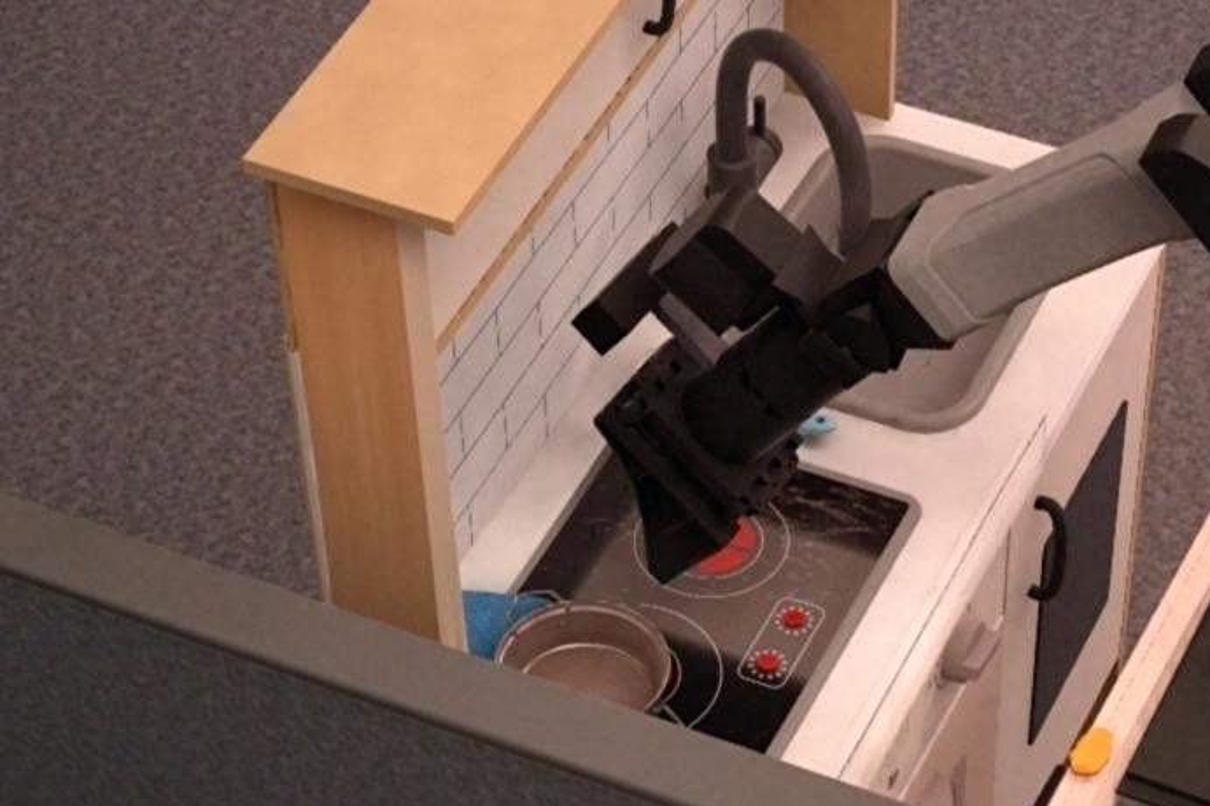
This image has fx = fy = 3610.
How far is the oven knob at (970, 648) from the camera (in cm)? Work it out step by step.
Real size ~ 4.1 cm
Opposite edges: (952, 681), (985, 622)
Size in pixels = sqrt((985 - 952)**2 + (681 - 622)**2) = 68 px
Depth = focal length * real size / size in pixels = 3610 * 4.1 / 68 = 217.7 cm
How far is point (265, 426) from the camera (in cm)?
311.4
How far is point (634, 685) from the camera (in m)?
2.051
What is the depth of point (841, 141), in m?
2.129
